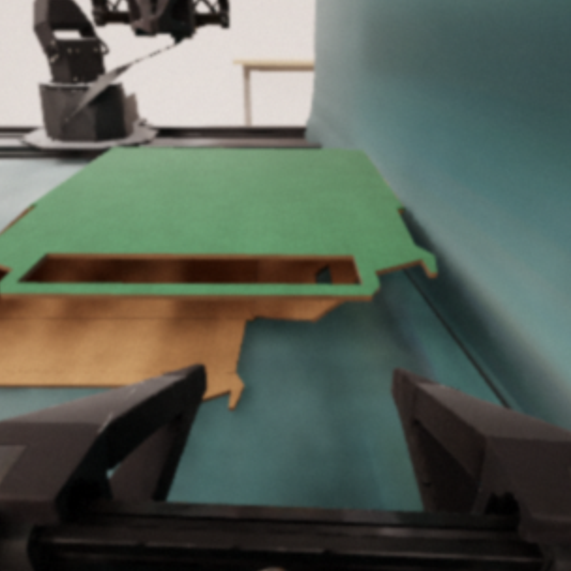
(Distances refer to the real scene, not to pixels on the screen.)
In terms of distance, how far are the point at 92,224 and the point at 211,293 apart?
0.345ft

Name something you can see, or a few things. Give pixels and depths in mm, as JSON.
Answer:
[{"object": "gable box", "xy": [185, 231], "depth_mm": 234}]

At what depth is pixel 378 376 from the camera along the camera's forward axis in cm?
25.9

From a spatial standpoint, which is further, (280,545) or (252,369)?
(252,369)

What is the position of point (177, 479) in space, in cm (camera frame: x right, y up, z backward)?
(-4.9, -8.9, -19.0)

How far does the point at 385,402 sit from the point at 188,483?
0.11m

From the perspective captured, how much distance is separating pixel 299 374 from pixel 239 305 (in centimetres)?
8.8

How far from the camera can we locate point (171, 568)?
0.08 meters

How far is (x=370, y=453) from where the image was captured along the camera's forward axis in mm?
206

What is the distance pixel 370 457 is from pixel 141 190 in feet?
0.71

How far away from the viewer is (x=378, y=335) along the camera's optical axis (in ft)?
0.98

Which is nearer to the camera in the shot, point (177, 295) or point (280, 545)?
point (280, 545)

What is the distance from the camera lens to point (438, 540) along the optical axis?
76 millimetres

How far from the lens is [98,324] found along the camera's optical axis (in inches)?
11.87

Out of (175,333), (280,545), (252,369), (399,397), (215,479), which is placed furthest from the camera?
(175,333)

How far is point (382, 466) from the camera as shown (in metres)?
0.20

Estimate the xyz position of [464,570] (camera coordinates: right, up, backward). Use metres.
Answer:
(0.034, -0.055, -0.077)

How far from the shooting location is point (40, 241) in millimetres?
221
